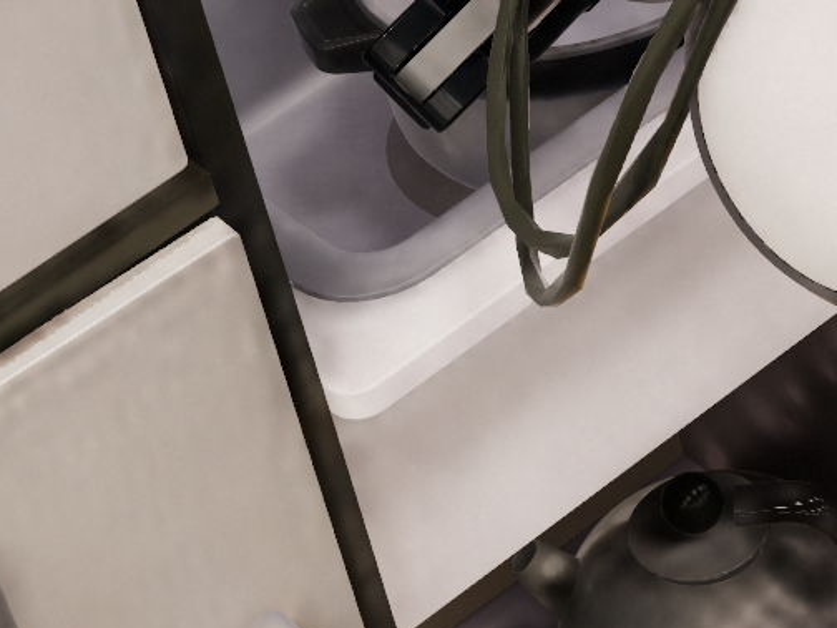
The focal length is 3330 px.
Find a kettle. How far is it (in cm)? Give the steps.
Position in the image: (691, 502)
Edges: (672, 478), (721, 576)
Size in pixels = sqrt((721 - 672)^2 + (576 - 478)^2) = 110 px
Actual size ≈ 3.9 cm
Distance = focal length * actual size / size in pixels = 3330 * 3.9 / 110 = 118.1 cm
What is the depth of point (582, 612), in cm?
122.0
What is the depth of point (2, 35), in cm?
69.6
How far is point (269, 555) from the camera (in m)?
0.812
